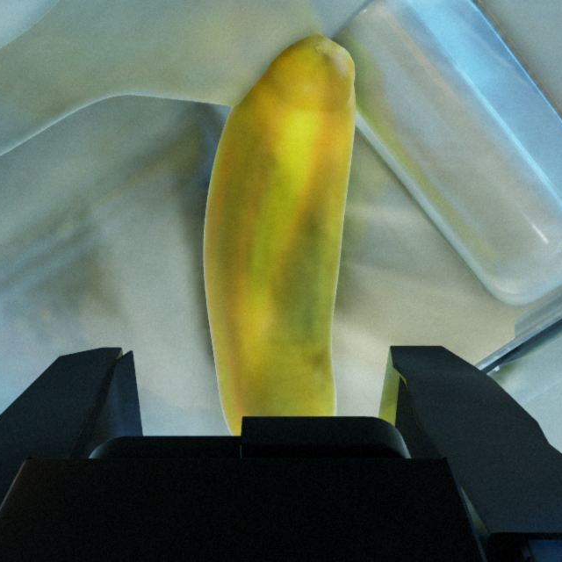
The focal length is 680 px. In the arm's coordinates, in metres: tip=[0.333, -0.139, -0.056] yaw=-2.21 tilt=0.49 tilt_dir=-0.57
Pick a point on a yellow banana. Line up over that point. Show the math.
Yellow banana: at (285, 160)
Spot straight below the gripper: (264, 395)
Gap right in the image ≈ 0.005 m
Gap up in the image ≈ 0.042 m
Image right, in the arm's axes = (cos(yaw), sin(yaw)) = (cos(-2.21), sin(-2.21)) = (-0.597, -0.803)
Image up, in the arm's axes = (-sin(yaw), cos(yaw)) = (0.803, -0.597)
Move = gap right × image right + gap up × image up = 0.005 × (-0.597, -0.803) + 0.042 × (0.803, -0.597) = (0.031, -0.029) m
New position = tip + move = (0.333, -0.139) + (0.031, -0.029) = (0.364, -0.168) m
Length of the move = √(0.031² + (-0.029)²) = 0.042 m
Already lined up (within 0.02 m)? 0.042 ≥ 0.02, so no
